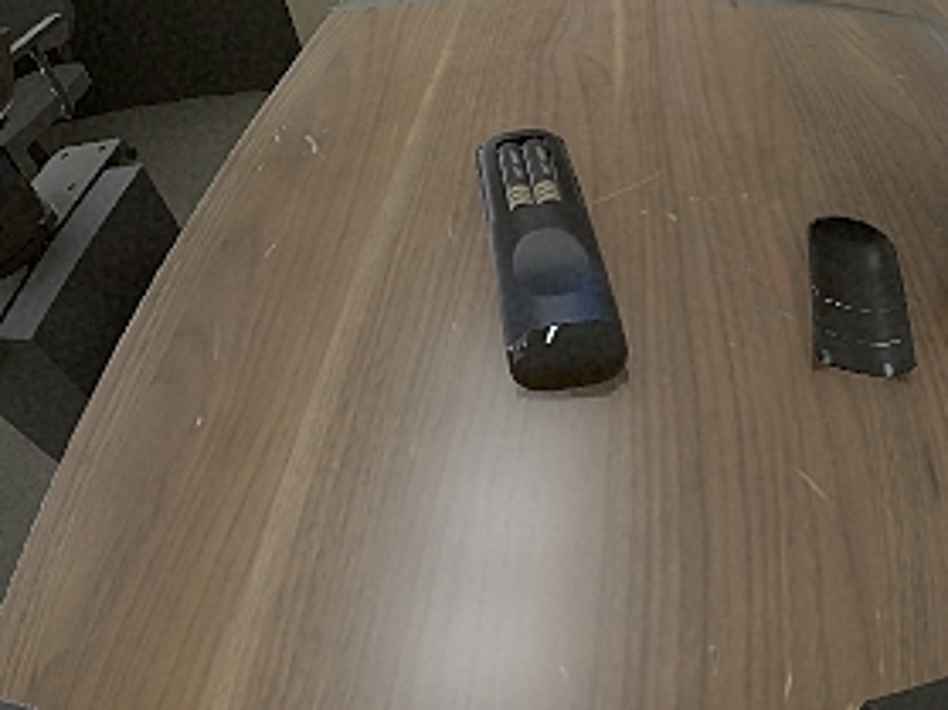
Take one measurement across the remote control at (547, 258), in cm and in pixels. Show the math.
Actual size ≈ 4.1 cm
Endpoints: (493, 268), (601, 249)
Size in the image = √((601 - 493)² + (268 - 249)²) = 110 px
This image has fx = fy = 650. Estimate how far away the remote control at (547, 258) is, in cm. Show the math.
Depth = focal length × actual size / size in the image = 650 × 4.1 / 110 = 24.2 cm
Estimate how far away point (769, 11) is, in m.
0.359
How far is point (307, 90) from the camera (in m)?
0.380
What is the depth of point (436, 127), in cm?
32.7
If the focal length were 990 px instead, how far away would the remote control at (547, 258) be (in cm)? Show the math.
Depth = focal length × actual size / size in the image = 990 × 4.1 / 110 = 36.9 cm
